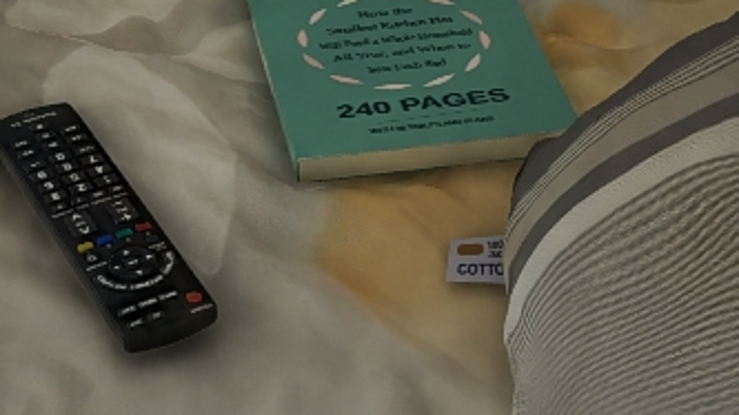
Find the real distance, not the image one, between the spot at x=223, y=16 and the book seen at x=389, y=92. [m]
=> 0.142 m
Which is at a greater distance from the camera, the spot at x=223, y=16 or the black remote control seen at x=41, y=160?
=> the spot at x=223, y=16
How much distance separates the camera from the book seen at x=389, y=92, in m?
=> 0.923 m
